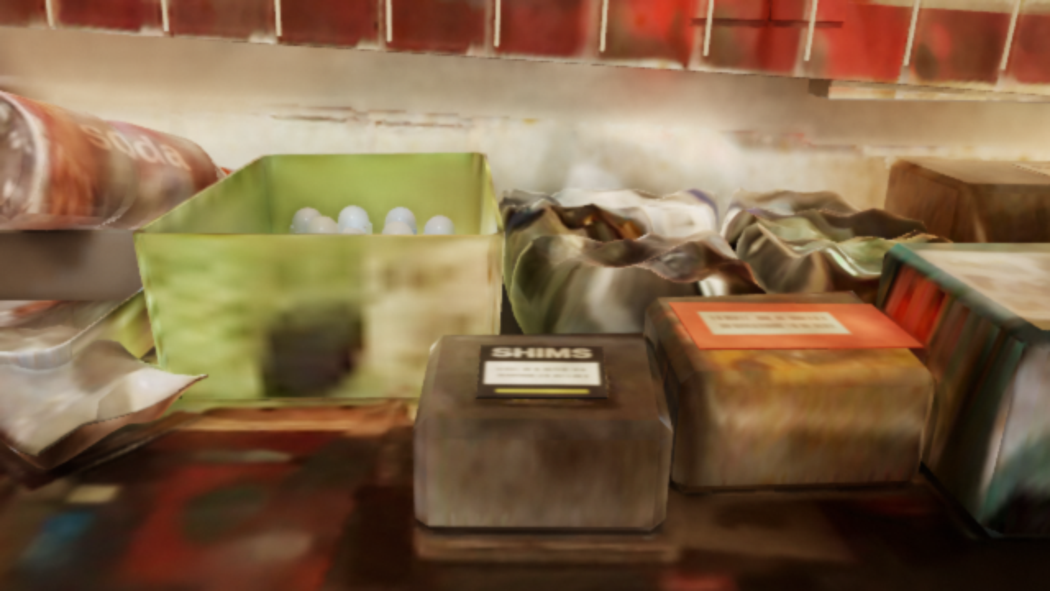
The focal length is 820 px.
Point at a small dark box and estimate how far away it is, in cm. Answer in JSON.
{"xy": [558, 409], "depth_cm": 22.5}
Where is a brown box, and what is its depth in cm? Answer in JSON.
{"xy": [778, 407], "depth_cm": 24.0}
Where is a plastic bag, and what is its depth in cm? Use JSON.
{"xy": [82, 416], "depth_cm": 24.5}
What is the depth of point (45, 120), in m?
0.293
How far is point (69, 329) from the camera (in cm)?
30.0
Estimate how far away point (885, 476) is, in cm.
25.1
